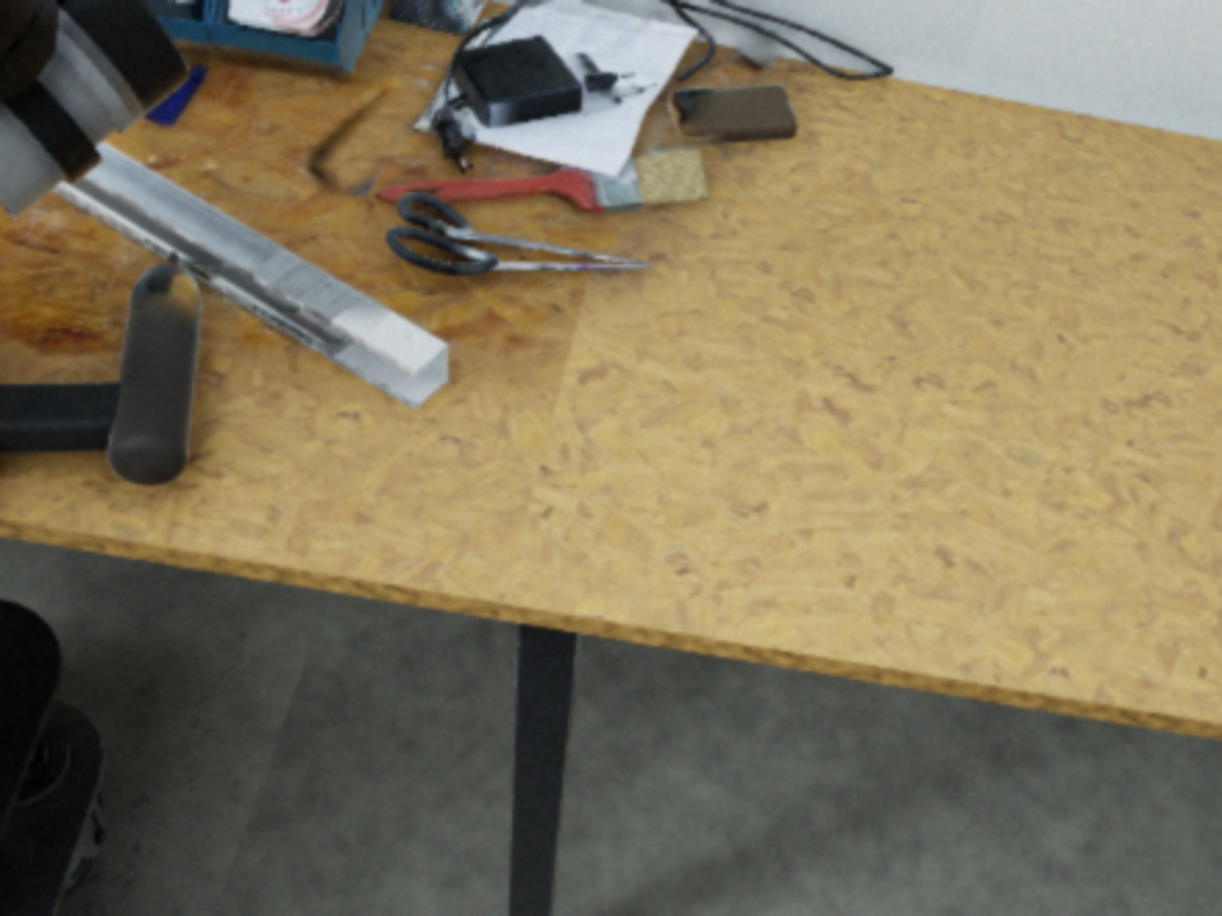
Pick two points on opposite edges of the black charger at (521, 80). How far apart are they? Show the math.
Actual span: about 8.6 cm
Endpoints: (463, 91), (570, 71)
Span in the image = sqrt((570 - 463)^2 + (91 - 71)^2) = 109 px
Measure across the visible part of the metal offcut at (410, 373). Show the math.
Actual span: about 5.1 cm
Endpoints: (389, 395), (442, 342)
Span in the image = sqrt((442 - 389)^2 + (395 - 342)^2) = 75 px
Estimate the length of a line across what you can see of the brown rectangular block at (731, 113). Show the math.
Actual span: about 10.4 cm
Endpoints: (671, 118), (792, 110)
Span in the image = sqrt((792 - 671)^2 + (118 - 110)^2) = 121 px
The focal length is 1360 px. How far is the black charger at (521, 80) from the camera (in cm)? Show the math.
Distance = focal length * actual span / span in the image = 1360 * 8.6 / 109 = 107.3 cm
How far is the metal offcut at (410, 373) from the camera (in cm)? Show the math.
Distance = focal length * actual span / span in the image = 1360 * 5.1 / 75 = 92.5 cm
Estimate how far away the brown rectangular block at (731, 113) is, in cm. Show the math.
Distance = focal length * actual span / span in the image = 1360 * 10.4 / 121 = 116.9 cm
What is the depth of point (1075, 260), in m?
1.09
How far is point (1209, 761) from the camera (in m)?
1.77
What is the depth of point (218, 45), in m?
1.08
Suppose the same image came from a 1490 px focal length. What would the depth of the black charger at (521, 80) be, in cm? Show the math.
Distance = focal length * actual span / span in the image = 1490 * 8.6 / 109 = 117.6 cm
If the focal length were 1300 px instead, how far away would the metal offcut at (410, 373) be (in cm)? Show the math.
Distance = focal length * actual span / span in the image = 1300 * 5.1 / 75 = 88.4 cm
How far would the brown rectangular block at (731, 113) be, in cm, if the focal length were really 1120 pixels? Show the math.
Distance = focal length * actual span / span in the image = 1120 * 10.4 / 121 = 96.3 cm
